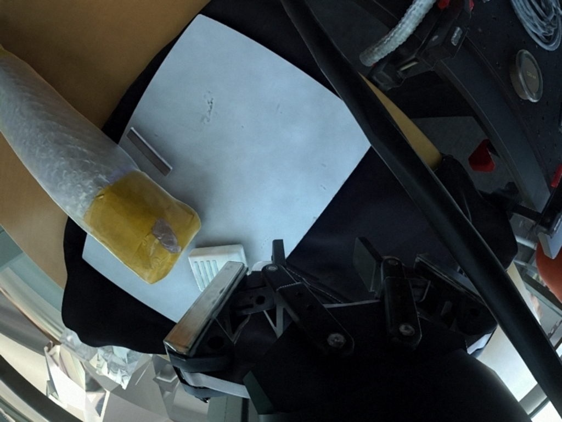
The flat metal stick seen at [152, 155]: lateral and vertical shift needed to align the TCP? Round it.
Answer: left by 6 inches, up by 3 inches
How far forward until the jaws are level with the flat metal stick seen at [152, 155]? Round it.
Answer: 2 inches
Which direction and how far sideways to align the fingertips with the spot at [131, 96]? Round it.
Answer: left by 6 inches
Could you tell me the side and height adjustment to line the gripper up with the spot at [261, 20]? Round it.
Answer: left by 2 inches, up by 7 inches
Tell me how much farther the gripper must advance to line up with the spot at [131, 96]. Round it.
Answer: 2 inches
